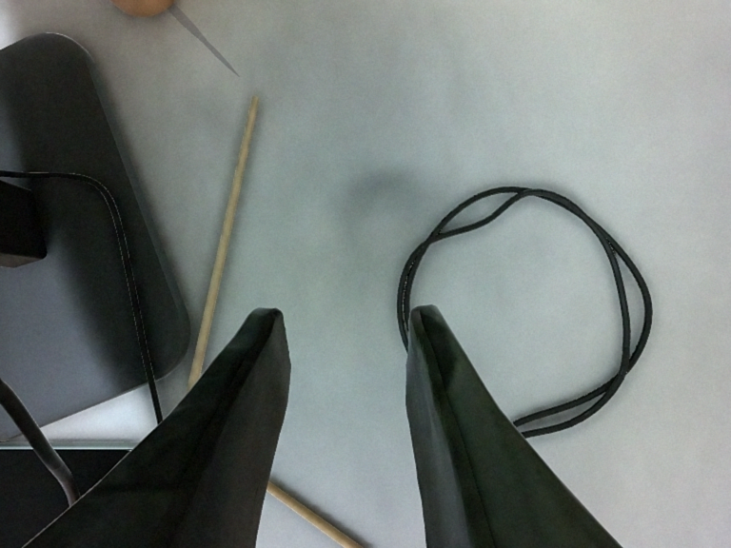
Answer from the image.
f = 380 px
A string stretched from the coiled black cable located at (523, 191) to the wooden chopstick located at (236, 181) would measure 17 cm.
The depth at the coiled black cable located at (523, 191) is 21 cm.
The wooden chopstick located at (236, 181) lies at roughly 23 cm from the camera.
Between point (694, 393) and point (531, 461), the nearer to the camera turns out to be point (531, 461).
